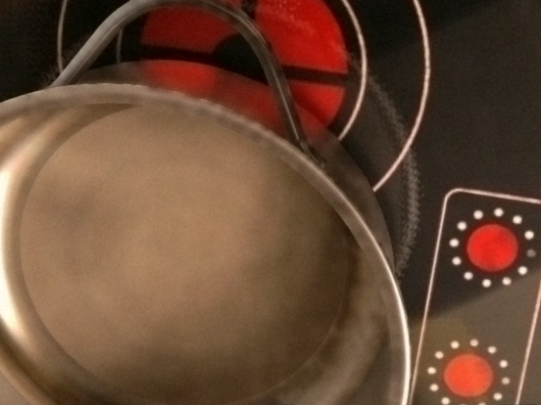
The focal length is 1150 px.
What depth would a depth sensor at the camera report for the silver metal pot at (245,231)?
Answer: 29.5 centimeters
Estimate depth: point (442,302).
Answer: 29.6 centimeters
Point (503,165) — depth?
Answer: 28.0 centimeters
